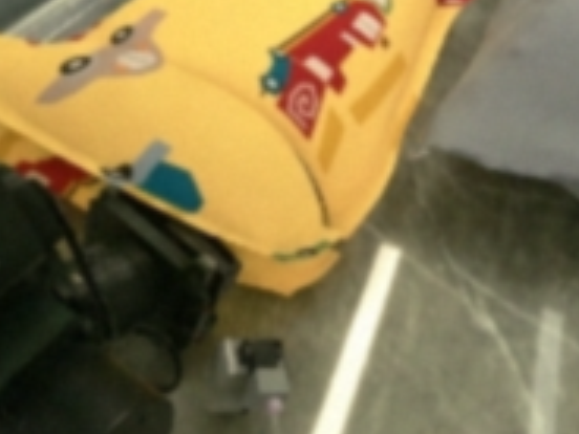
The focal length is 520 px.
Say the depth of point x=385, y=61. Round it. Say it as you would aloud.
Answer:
forty-four centimetres
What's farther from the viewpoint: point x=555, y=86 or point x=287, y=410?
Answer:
point x=555, y=86
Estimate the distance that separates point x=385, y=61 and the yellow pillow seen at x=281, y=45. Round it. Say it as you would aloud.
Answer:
nine centimetres
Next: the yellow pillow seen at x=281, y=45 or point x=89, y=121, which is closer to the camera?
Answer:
point x=89, y=121
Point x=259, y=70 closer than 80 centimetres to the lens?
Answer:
yes
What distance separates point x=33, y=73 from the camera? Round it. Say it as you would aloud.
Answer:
thirty-six centimetres
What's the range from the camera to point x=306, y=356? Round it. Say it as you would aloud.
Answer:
thirty-eight centimetres
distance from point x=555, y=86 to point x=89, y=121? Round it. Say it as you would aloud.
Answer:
thirty-five centimetres
